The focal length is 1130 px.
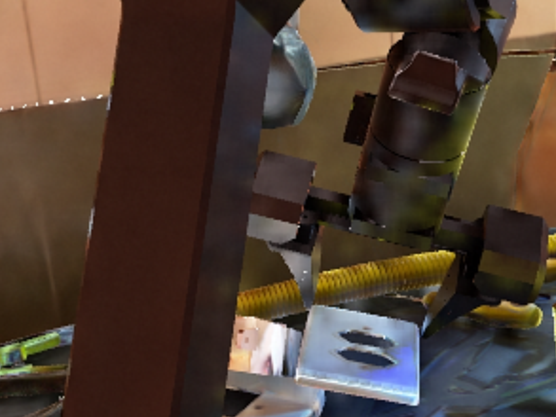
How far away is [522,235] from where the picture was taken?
0.692 m

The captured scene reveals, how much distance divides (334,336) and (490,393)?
0.101 m

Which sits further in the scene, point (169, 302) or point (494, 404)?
point (494, 404)

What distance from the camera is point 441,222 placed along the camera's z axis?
69.1 centimetres

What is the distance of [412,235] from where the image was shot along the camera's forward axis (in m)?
0.673

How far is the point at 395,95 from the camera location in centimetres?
59.7

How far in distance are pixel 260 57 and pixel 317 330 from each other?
1.265ft

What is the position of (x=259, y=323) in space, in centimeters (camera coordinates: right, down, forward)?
(-1.2, 7.1, 69.3)

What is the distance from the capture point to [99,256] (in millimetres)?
333

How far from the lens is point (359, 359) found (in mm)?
749

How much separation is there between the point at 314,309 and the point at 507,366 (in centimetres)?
12.9

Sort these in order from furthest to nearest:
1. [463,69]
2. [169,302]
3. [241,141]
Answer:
[463,69], [241,141], [169,302]

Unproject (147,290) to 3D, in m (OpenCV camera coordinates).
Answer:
(-0.038, 0.024, 0.325)

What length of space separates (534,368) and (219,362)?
16.72 inches

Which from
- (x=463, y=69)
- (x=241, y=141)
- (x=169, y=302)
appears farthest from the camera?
(x=463, y=69)

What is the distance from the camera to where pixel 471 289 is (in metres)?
0.696

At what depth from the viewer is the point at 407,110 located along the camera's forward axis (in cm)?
62.3

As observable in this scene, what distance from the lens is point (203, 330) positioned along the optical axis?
1.077ft

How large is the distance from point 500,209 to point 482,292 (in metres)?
0.056

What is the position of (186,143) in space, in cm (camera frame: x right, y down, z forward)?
(-2.7, -1.9, 33.1)

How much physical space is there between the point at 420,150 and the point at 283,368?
0.564 feet

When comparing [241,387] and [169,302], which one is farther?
[241,387]
